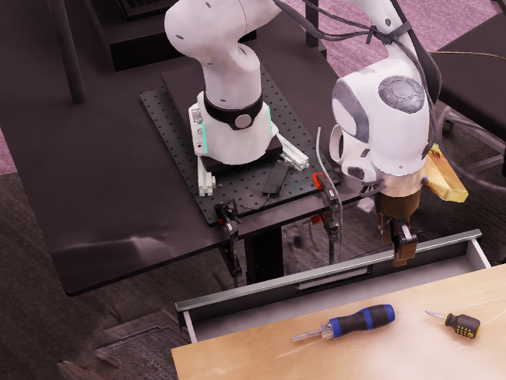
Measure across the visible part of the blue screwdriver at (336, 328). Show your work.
Physical size ~ 18.1 cm
Edges: (292, 341), (394, 311)
Size in pixels = sqrt((394 - 292)**2 + (341 - 311)**2) = 106 px
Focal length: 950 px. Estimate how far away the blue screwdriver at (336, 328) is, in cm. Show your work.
Distance from the camera = focal length * physical size / size in pixels = 950 * 18.1 / 106 = 162.2 cm
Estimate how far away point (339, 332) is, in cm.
160.9
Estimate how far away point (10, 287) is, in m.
2.781
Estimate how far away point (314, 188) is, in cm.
201.6
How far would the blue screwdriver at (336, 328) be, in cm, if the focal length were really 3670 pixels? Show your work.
Distance from the camera = focal length * physical size / size in pixels = 3670 * 18.1 / 106 = 626.7 cm
